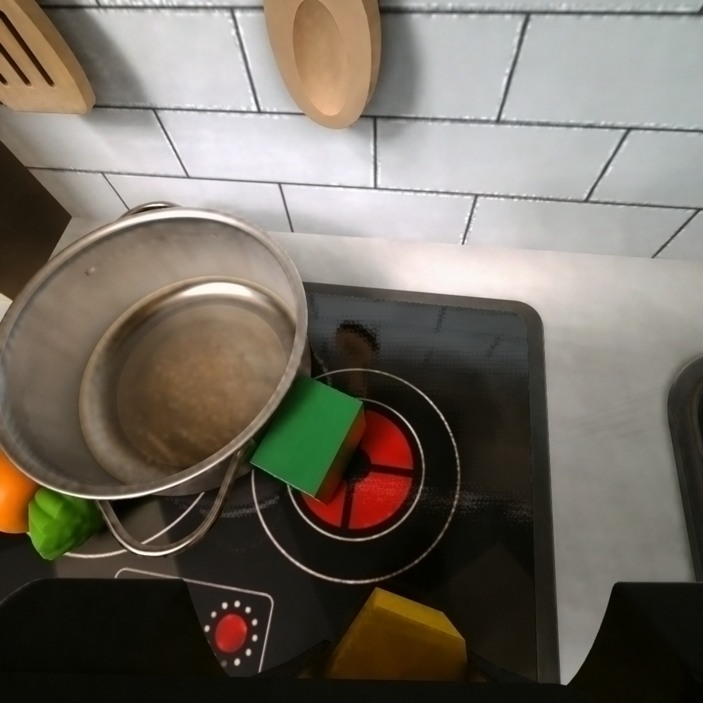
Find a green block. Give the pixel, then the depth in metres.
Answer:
(295, 457), 0.144 metres

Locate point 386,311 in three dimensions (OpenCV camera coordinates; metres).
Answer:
(0.018, -0.021, 0.210)

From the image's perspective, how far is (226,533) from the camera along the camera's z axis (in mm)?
170

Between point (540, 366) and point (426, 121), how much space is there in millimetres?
120

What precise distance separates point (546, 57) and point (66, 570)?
26.8cm

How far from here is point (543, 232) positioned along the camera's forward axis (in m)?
0.211

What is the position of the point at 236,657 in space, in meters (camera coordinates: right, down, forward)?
(-0.043, 0.114, 0.152)

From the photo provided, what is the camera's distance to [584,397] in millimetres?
188

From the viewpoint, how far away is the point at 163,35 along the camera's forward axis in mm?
152

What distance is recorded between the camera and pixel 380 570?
16.1cm

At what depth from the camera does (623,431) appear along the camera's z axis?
180mm

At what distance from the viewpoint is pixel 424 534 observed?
16.5 centimetres

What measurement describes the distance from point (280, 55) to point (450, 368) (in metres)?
0.140

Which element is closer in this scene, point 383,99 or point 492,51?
point 492,51

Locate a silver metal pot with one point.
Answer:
(197, 321)

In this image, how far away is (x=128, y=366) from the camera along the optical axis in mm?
205

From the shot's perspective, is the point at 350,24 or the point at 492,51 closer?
the point at 350,24

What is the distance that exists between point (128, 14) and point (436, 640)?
0.739ft

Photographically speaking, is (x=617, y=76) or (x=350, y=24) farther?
(x=617, y=76)
